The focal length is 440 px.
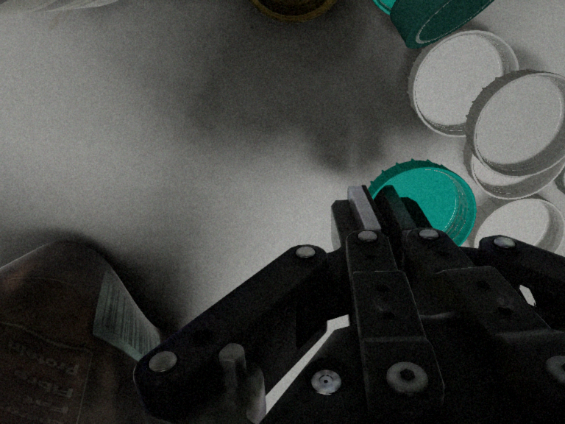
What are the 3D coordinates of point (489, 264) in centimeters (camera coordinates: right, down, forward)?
(5.5, 1.4, 11.7)

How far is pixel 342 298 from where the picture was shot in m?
0.123

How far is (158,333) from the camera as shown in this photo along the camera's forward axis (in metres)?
0.231

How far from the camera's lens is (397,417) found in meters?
0.067

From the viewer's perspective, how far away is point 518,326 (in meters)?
0.083

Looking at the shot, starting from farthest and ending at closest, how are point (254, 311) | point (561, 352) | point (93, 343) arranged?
point (93, 343), point (254, 311), point (561, 352)

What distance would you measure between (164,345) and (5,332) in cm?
11.5

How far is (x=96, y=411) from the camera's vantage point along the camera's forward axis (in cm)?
16.9

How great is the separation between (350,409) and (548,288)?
6.2 centimetres

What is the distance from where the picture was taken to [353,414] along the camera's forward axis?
0.075 meters

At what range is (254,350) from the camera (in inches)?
3.92

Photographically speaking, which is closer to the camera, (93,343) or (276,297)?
(276,297)

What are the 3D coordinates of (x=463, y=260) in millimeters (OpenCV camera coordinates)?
(46, 12, 112)

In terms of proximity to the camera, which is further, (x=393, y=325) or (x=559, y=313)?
(x=559, y=313)

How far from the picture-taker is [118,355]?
0.186m

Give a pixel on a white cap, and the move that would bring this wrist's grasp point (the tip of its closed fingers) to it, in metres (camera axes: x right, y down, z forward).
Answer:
(532, 131), offset (0.066, -0.032, 0.006)

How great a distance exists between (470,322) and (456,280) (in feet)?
0.035

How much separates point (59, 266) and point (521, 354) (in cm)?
18.0
